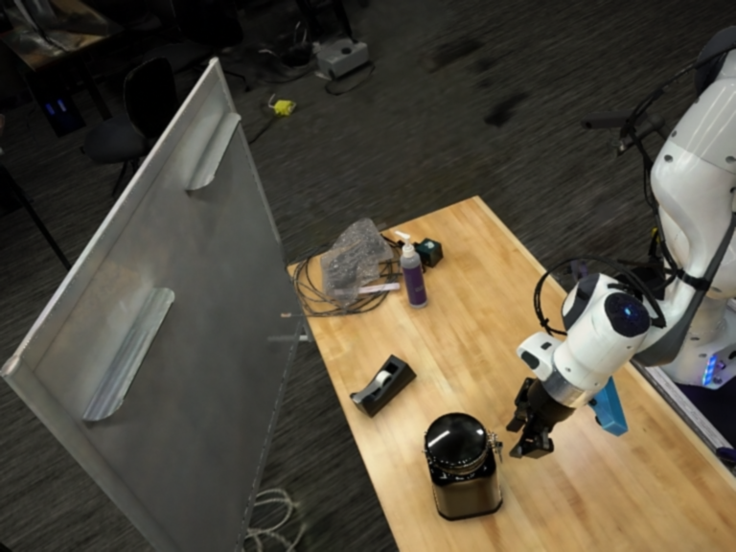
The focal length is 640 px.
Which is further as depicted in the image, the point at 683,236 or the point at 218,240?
the point at 218,240

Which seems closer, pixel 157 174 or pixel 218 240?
pixel 157 174

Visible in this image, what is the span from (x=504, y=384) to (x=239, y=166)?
3.807ft

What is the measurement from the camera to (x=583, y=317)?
3.010 ft

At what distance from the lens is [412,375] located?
55.54 inches

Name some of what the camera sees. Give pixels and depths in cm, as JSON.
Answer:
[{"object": "purple pump bottle", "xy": [415, 289], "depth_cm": 153.5}, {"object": "crumpled plastic bag", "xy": [346, 271], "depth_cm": 163.4}, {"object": "small dark green box", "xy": [436, 254], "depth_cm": 166.8}, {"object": "black tape dispenser", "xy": [400, 373], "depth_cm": 137.6}, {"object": "large grey board", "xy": [144, 356], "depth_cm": 137.2}, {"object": "black square jar", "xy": [469, 475], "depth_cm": 108.0}]

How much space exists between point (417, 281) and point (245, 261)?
0.781 metres

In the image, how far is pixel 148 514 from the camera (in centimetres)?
148.1

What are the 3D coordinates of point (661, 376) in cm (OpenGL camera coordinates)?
(60.6, -20.7, -132.4)

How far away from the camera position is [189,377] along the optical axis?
1704 millimetres

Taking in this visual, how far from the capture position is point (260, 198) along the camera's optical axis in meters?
2.243

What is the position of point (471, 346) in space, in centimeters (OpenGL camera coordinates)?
(23.5, -16.0, -146.0)

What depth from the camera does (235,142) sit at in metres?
2.051

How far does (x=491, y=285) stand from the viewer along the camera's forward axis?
159.2 cm

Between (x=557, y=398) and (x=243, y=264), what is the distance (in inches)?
52.52

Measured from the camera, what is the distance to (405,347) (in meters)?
1.496

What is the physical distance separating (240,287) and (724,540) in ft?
4.789

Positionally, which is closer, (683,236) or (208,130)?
(683,236)
